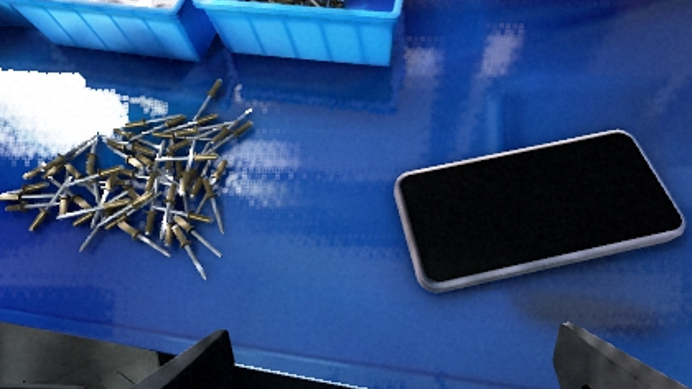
[request] I want to touch the spot at pixel x=346, y=20. How should I move, in my own frame, in inches? Count right and up and forward as positive.
[reply] -1.0, 3.2, 8.7
[request] The black phone at x=503, y=229 — depth, in inches?
[reply] 9.3
[request] Gripper needs to go left or right to reach the black phone at x=503, y=229?
[reply] right
